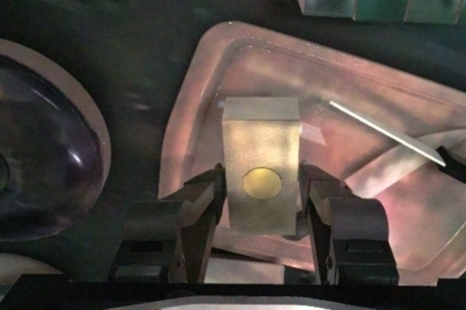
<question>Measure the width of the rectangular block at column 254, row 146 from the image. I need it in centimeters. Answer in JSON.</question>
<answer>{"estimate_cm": 3.4}</answer>
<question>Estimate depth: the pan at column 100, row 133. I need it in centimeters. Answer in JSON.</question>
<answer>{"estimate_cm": 20.6}</answer>
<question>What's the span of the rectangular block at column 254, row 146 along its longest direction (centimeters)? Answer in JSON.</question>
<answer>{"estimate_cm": 7.3}</answer>
